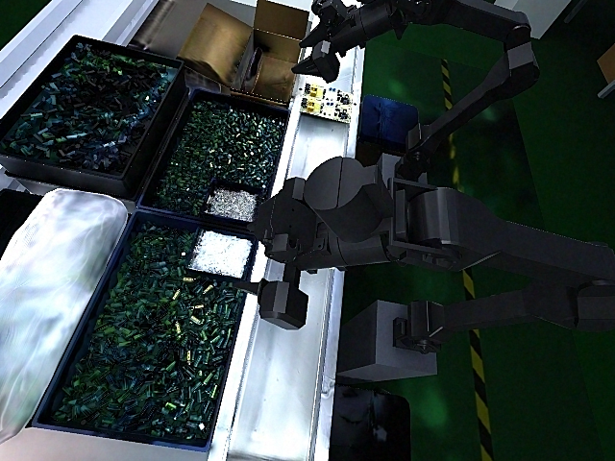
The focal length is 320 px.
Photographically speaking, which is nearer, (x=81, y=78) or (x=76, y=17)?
(x=81, y=78)

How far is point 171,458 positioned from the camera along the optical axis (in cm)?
55.9

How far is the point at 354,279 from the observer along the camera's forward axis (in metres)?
1.50

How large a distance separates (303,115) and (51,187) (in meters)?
0.67

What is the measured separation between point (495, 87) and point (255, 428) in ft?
2.63

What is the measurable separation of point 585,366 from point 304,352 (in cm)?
161.5

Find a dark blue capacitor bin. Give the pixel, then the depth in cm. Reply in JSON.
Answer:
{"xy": [64, 371], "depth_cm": 53.7}

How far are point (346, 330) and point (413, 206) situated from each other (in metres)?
0.72

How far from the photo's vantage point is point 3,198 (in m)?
0.67

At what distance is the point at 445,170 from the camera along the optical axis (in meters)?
1.94

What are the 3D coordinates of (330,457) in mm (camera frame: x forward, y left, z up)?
(860, -61, -617)

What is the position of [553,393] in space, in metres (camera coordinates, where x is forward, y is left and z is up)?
(1.414, -1.100, -0.727)

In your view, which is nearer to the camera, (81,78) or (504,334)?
(81,78)

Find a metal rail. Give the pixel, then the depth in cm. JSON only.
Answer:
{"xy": [230, 393], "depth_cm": 54.9}

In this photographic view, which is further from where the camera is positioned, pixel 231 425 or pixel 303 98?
pixel 303 98

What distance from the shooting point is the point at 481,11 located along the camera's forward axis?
0.53 metres

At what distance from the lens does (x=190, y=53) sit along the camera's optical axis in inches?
34.83

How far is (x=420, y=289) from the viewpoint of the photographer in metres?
1.54

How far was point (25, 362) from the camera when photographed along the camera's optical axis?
0.49 meters
